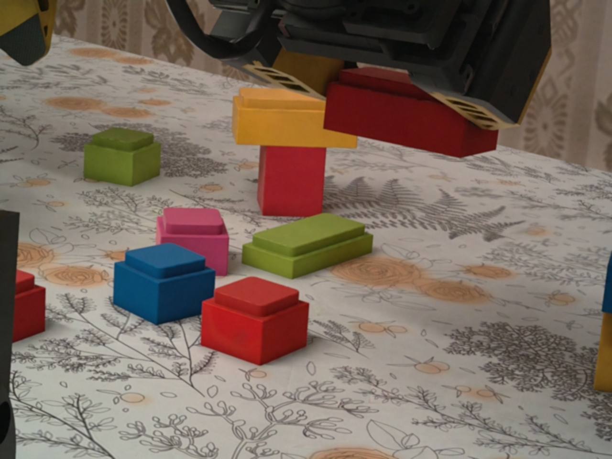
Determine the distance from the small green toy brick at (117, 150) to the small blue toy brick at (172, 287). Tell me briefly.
0.216 meters
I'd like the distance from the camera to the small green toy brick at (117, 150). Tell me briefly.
0.856 meters from the camera.
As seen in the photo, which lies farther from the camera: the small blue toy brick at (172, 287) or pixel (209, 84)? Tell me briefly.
Pixel (209, 84), I'd say.
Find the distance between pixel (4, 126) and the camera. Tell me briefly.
Maybe 0.970 meters.
